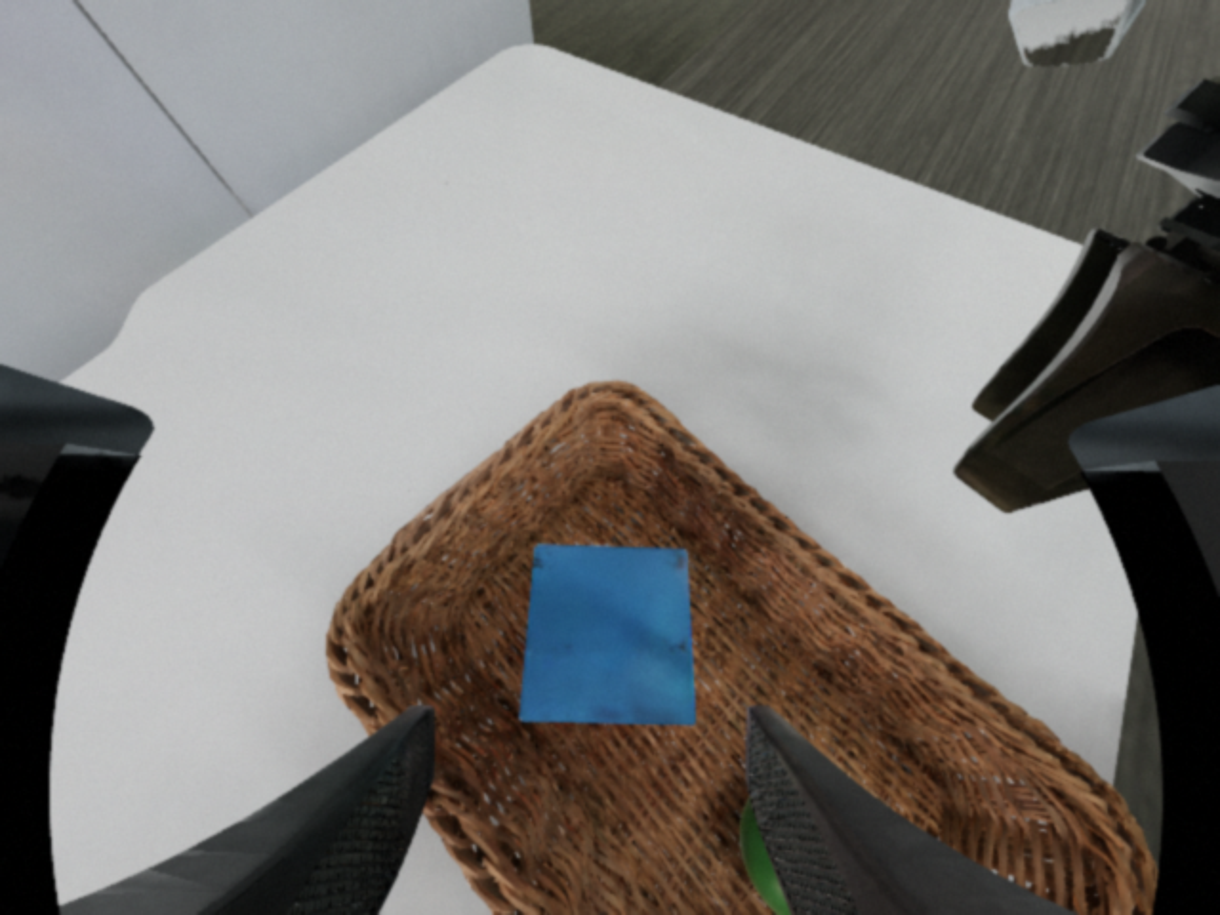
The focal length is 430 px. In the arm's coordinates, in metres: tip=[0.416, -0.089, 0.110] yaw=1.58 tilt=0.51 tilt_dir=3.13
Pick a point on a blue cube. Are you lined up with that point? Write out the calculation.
Blue cube: pixel (588, 620)
Spot straight below the gripper: (596, 696)
Offset right in the image ≈ -0.002 m
Offset up in the image ≈ 0.029 m
Image right, in the arm's axes = (cos(yaw), sin(yaw)) = (cos(1.58), sin(1.58)) = (-0.009, 1.000)
Image up, in the arm's axes = (-sin(yaw), cos(yaw)) = (-1.000, -0.009)
Move = offset right · image right + offset up · image up = -0.002 · (-0.009, 1.000) + 0.029 · (-1.000, -0.009) = (-0.029, -0.002) m
Target = tip + move = (0.416, -0.089) + (-0.029, -0.002) = (0.387, -0.091) m
Distance to move = √((-0.029)² + (-0.002)²) = 0.029 m
Lined up (within 0.02 m)? 0.029 ≥ 0.02, so no
